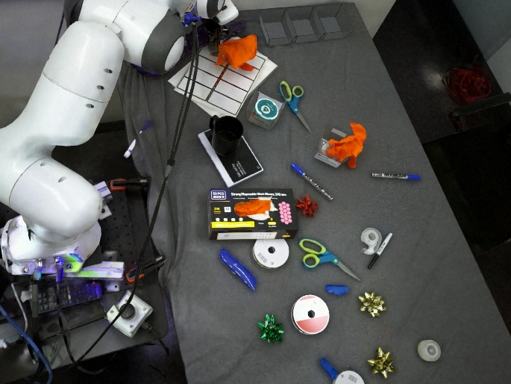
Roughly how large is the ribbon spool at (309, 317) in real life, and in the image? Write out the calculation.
Real size ≈ 10.0 cm
Edges: (309, 295), (309, 334)
Size in the image = 334 − 295 = 39 px
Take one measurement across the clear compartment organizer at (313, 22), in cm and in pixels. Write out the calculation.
Real size ≈ 13.2 cm
Edges: (304, 6), (307, 41)
Size in the image = √((307 − 304)² + (41 − 6)²) = 35 px
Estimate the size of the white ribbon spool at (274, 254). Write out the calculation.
Real size ≈ 10.1 cm
Edges: (253, 254), (288, 254)
Size in the image = 288 − 253 = 35 px
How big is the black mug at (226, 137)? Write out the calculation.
Real size ≈ 11.9 cm
Edges: (226, 115), (226, 155)
Size in the image = 155 − 115 = 40 px
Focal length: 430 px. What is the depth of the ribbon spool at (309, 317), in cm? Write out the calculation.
Depth = focal length × real size / size in the image = 430 × 10.0 / 39 = 110.3 cm
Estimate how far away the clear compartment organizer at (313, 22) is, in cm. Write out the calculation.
Depth = focal length × real size / size in the image = 430 × 13.2 / 35 = 162.2 cm
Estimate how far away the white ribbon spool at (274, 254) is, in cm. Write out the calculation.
Depth = focal length × real size / size in the image = 430 × 10.1 / 35 = 124.1 cm
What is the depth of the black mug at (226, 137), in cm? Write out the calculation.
Depth = focal length × real size / size in the image = 430 × 11.9 / 40 = 127.9 cm
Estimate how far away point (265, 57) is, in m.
1.463
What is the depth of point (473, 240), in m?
1.636
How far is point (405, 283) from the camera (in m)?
1.241
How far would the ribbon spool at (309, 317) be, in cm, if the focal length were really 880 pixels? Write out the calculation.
Depth = focal length × real size / size in the image = 880 × 10.0 / 39 = 225.6 cm
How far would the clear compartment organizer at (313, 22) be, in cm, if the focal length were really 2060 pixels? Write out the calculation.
Depth = focal length × real size / size in the image = 2060 × 13.2 / 35 = 776.9 cm
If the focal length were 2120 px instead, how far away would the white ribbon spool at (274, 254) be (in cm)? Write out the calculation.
Depth = focal length × real size / size in the image = 2120 × 10.1 / 35 = 611.8 cm
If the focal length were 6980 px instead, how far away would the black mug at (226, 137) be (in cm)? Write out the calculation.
Depth = focal length × real size / size in the image = 6980 × 11.9 / 40 = 2076.6 cm
